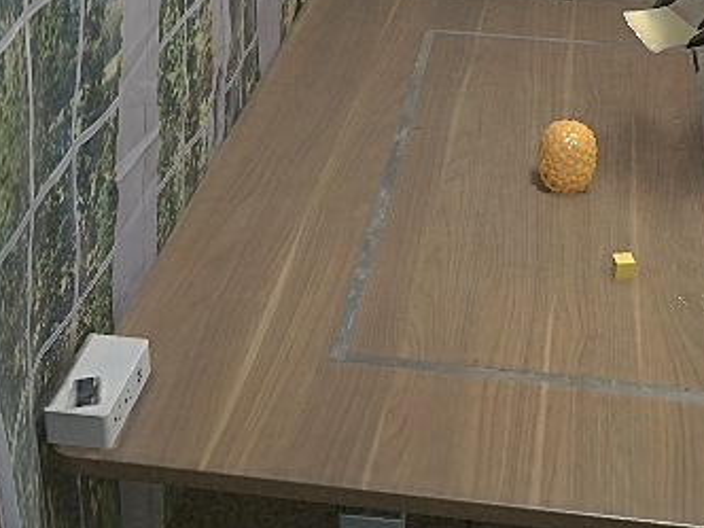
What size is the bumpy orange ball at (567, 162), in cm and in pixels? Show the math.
Actual span ≈ 10.3 cm
Endpoints: (567, 120), (567, 192)
Span in the image = 192 - 120 = 72 px
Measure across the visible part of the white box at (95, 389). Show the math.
Actual span ≈ 8.1 cm
Endpoints: (64, 373), (131, 408)
Span in the image = √((131 - 64)² + (408 - 373)²) = 76 px
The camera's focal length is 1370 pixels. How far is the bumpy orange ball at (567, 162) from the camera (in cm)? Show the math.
Depth = focal length × actual span / span in the image = 1370 × 10.3 / 72 = 196.0 cm
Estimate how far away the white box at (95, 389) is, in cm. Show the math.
Depth = focal length × actual span / span in the image = 1370 × 8.1 / 76 = 146.0 cm
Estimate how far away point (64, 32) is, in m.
1.333
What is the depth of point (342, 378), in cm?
156.0
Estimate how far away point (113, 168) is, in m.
1.579
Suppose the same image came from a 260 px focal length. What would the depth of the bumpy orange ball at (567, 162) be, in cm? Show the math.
Depth = focal length × actual span / span in the image = 260 × 10.3 / 72 = 37.2 cm
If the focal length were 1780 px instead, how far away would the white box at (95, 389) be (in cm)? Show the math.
Depth = focal length × actual span / span in the image = 1780 × 8.1 / 76 = 189.7 cm
